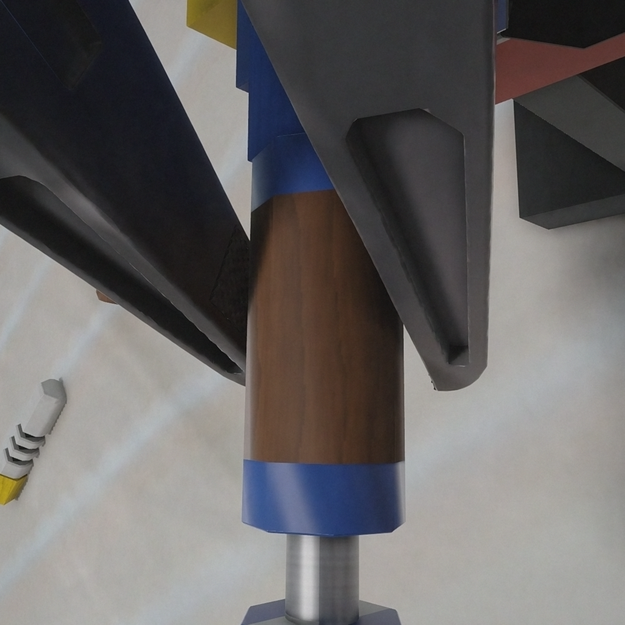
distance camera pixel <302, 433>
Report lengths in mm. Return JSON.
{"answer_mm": 75}
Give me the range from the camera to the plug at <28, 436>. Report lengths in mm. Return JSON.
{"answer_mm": 394}
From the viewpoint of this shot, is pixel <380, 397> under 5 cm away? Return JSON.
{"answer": false}
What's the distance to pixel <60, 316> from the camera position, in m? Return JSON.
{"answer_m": 0.402}
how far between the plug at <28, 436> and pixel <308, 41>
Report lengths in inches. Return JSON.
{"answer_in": 15.7}
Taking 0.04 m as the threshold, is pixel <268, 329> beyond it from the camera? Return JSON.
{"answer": true}
